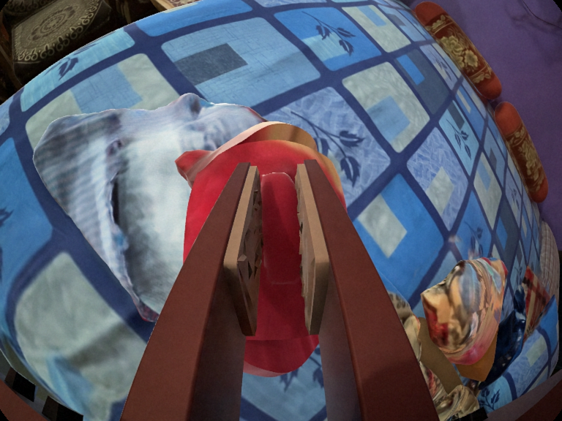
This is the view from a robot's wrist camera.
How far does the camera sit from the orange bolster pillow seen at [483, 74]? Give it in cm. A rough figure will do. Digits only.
69
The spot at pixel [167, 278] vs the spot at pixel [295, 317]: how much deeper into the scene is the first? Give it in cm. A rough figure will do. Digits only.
13
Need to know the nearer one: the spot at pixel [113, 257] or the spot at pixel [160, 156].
spot at pixel [113, 257]
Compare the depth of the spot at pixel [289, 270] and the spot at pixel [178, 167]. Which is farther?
spot at pixel [178, 167]
